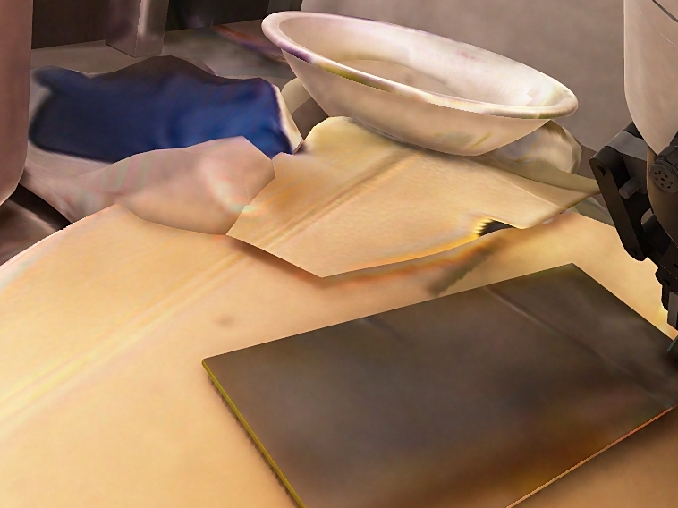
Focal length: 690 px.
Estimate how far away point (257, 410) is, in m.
0.218
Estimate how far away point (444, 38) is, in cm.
53.7
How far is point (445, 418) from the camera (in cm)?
24.2
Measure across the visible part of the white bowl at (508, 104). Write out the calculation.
Physical size ≈ 16.5 cm
Edges: (270, 40), (541, 125)
Size in pixels = √((541 − 270)² + (125 − 40)²) = 284 px
